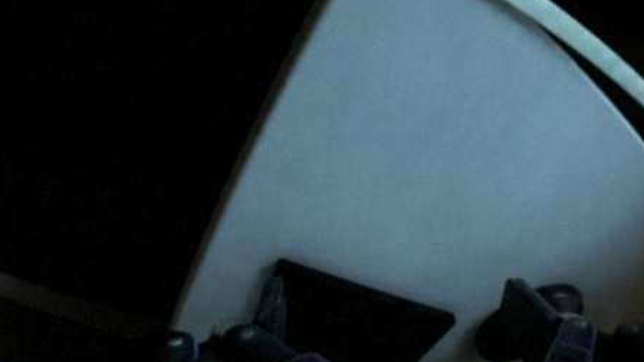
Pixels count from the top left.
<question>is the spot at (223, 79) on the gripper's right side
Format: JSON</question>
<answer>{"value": false}</answer>
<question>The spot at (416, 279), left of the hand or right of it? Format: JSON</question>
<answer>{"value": "right"}</answer>
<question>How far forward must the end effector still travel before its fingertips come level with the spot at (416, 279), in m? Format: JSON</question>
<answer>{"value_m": 0.063}</answer>
